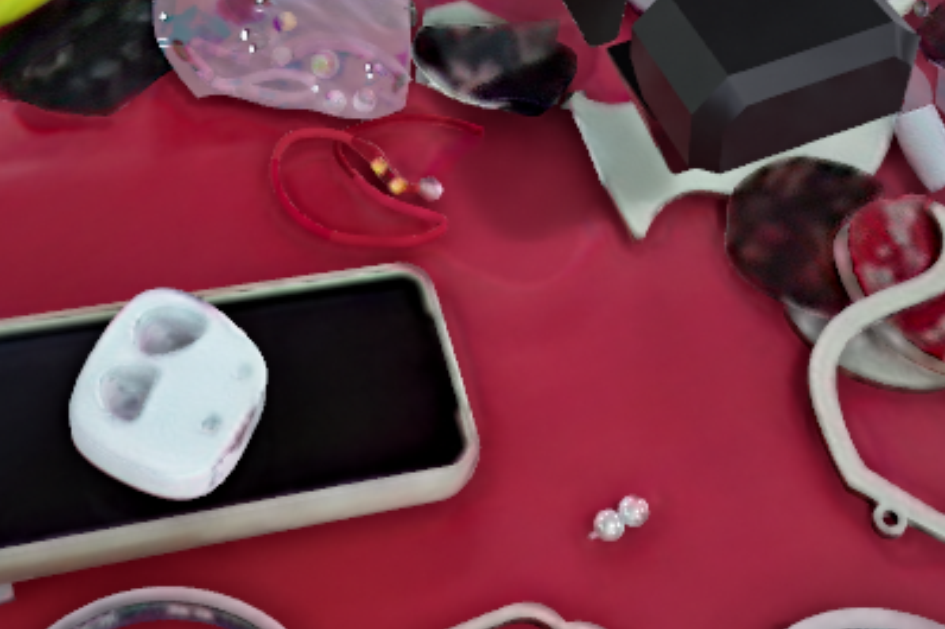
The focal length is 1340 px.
[request] Before I do anything, I need to know how wide the white block is. [inches] Answer in a sentence.
[reply] The real-world width of the white block is close to 1.9 inches.
[request] Find the distance between the white block and the camera. [inches] Answer in a sentence.
[reply] The white block is at a depth of 14.3 inches.
